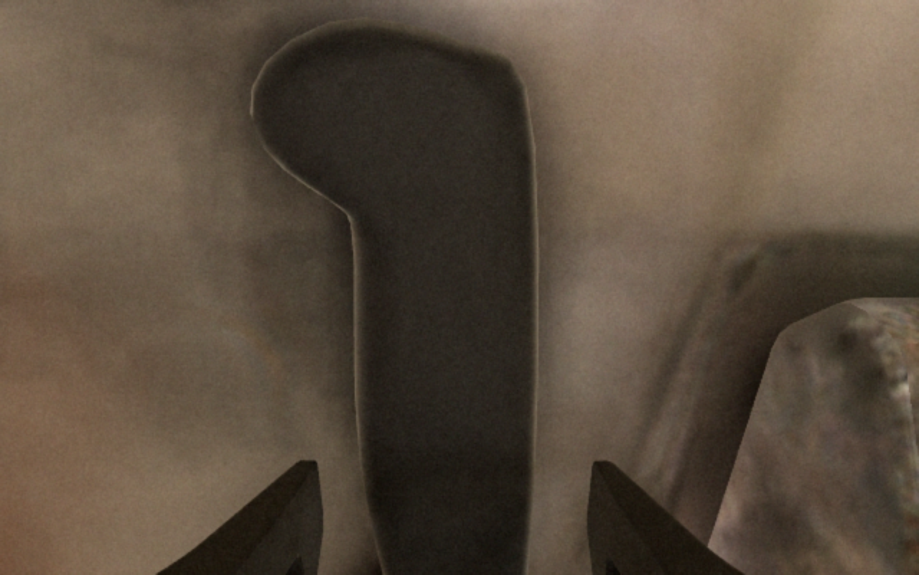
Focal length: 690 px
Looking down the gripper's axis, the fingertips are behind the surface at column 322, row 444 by 1.2 cm.
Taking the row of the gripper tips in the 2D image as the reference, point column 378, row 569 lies below it.
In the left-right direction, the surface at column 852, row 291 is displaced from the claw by 7.8 cm right.
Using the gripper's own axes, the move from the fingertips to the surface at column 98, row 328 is 5.6 cm left, 2.7 cm up and 0.5 cm forward.
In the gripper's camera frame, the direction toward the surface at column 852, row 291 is up.
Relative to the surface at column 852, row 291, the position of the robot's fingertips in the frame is lower.
